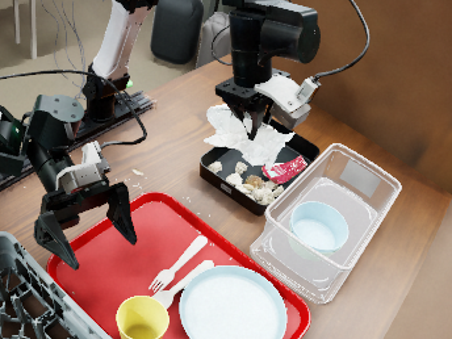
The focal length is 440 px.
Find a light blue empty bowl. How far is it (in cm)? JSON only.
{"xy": [319, 217], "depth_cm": 88.9}
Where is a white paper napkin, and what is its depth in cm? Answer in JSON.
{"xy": [229, 129], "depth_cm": 68.6}
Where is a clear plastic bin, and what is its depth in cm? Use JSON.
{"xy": [360, 199], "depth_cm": 99.5}
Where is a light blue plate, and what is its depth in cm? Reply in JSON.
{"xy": [248, 319], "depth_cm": 72.2}
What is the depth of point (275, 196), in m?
0.946
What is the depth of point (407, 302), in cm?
76.9
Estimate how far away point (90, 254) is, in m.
0.753
